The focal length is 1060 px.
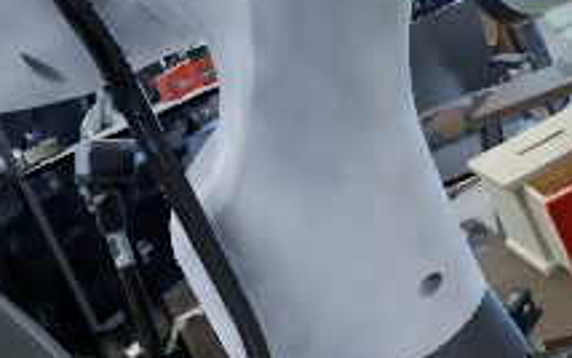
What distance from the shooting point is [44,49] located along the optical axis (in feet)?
1.31

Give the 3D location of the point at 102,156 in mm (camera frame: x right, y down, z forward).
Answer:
(-131, -16, 775)

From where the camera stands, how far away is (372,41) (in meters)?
0.38

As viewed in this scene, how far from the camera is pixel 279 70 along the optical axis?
36.4 cm

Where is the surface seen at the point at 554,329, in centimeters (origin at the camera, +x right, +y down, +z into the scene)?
(24.5, 13.8, 94.7)

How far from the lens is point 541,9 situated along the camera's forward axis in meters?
1.00

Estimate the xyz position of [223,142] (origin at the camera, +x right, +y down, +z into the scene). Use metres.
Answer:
(-0.022, -0.013, 0.383)

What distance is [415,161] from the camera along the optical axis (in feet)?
1.32

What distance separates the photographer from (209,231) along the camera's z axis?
14.80 inches

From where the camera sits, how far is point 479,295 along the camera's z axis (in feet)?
1.38

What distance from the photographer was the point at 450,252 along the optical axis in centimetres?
41.0

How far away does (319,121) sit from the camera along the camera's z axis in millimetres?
373
